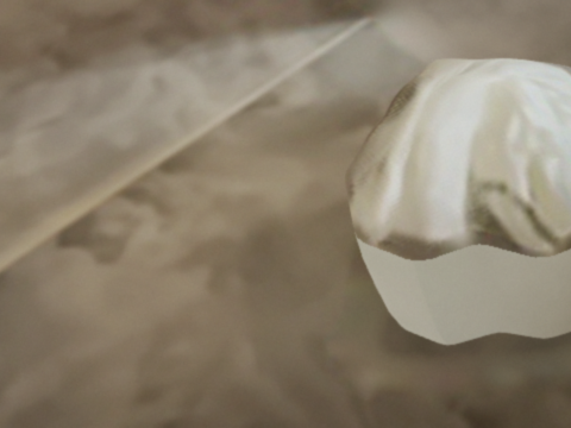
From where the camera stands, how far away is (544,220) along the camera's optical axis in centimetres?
138.0

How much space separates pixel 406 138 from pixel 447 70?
0.067 meters

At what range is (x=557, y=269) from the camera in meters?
1.388

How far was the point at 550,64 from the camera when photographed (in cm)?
146.8

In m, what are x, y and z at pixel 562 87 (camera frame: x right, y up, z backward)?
(0.152, 0.070, -1.436)

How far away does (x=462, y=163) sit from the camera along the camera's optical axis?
139.4 centimetres

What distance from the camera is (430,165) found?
4.605 feet

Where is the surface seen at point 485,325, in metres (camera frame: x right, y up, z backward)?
(0.111, -0.061, -1.443)

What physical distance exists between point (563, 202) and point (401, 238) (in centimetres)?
8.8

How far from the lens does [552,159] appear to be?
1.395m

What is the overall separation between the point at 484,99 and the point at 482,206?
59mm

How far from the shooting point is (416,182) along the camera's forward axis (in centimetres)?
140.2

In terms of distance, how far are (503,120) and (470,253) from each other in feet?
0.243

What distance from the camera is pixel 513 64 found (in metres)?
1.450

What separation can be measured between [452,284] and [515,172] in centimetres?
7.0

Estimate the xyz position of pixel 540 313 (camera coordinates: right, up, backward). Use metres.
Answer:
(0.139, -0.054, -1.419)

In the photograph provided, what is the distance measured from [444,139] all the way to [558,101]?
0.070 m

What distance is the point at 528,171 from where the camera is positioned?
138.9cm
